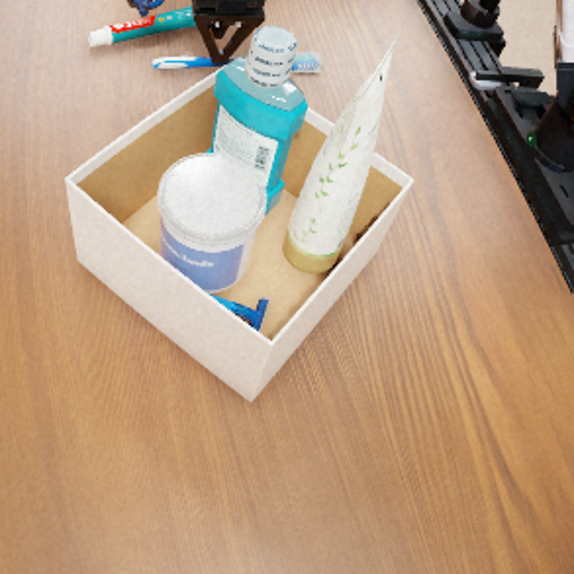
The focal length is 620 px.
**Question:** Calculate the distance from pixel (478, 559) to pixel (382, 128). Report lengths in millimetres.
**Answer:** 435

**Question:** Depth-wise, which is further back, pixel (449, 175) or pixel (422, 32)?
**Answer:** pixel (422, 32)

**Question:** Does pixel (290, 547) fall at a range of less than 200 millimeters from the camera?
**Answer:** no

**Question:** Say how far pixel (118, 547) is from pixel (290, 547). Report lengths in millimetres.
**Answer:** 118

